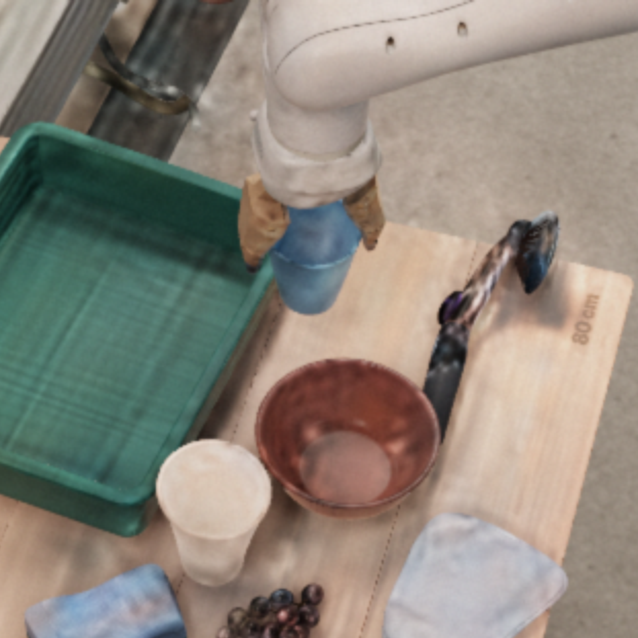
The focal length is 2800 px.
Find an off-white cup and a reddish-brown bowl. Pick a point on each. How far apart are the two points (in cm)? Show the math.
Off-white cup: pixel (206, 505), depth ≈ 226.9 cm
Reddish-brown bowl: pixel (378, 421), depth ≈ 236.3 cm
Gap across the image ≈ 14.9 cm
Depth gap = 236.3 - 226.9 = 9.4 cm
Straight-line distance = sqrt(gap across the image^2 + depth gap^2) = sqrt(14.9^2 + 9.4^2) = 17.6 cm
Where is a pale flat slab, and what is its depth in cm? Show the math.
Position in the image: (489, 589)
Opposite edges: (402, 566), (516, 634)
Span in the image = sqrt((516 - 402)^2 + (634 - 566)^2) = 133 px
Real span ≈ 11.0 cm
Distance from the camera = focal length * real span / span in the image = 2800 * 11.0 / 133 = 231.6 cm
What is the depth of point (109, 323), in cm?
239.7
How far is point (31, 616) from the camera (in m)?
2.21
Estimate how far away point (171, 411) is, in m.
2.36
